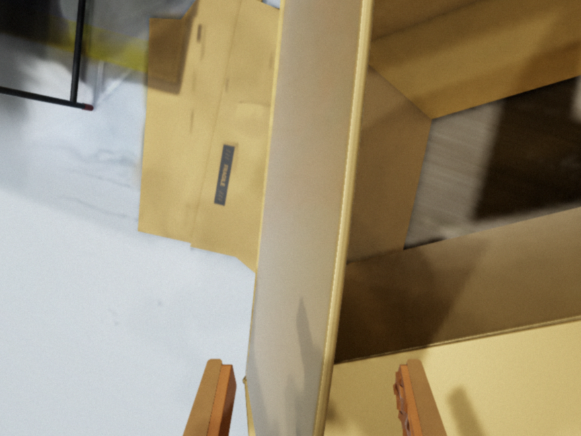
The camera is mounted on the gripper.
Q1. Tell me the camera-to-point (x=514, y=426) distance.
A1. 0.20 metres

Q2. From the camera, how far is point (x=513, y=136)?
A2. 0.50 metres

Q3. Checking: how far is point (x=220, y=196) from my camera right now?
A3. 1.44 metres

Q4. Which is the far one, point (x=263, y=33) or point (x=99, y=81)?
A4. Point (x=99, y=81)

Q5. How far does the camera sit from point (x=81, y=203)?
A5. 1.65 metres

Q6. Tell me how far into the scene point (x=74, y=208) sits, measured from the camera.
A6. 1.67 metres

